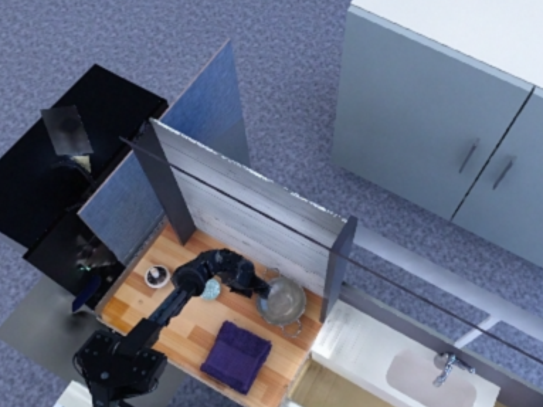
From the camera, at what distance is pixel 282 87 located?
6.520ft

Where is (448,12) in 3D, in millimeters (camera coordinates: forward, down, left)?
(1166, -439, -407)

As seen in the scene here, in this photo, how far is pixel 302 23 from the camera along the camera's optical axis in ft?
6.973

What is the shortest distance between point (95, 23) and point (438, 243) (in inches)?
61.55

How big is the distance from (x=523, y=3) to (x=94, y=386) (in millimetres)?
1173

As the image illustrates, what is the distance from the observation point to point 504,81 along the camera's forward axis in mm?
1084

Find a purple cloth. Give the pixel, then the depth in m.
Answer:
(236, 355), 1.033 m

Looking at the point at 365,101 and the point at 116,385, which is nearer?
the point at 116,385

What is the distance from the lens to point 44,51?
2.100 m

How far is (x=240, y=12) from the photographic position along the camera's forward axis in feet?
7.094

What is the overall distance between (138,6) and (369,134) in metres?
1.206

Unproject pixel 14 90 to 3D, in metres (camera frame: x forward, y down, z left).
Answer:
(2.024, -0.410, 0.917)

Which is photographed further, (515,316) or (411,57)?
(411,57)

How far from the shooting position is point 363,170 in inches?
67.45

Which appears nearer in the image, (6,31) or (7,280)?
(7,280)

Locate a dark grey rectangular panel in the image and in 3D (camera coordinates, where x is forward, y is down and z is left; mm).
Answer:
(64, 131), at (1263, -165, 466)

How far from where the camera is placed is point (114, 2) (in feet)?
7.233

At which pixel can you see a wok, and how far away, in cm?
(292, 304), 107.7 cm

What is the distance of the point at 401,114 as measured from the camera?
1.367 meters

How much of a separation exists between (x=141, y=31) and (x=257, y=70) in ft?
1.612
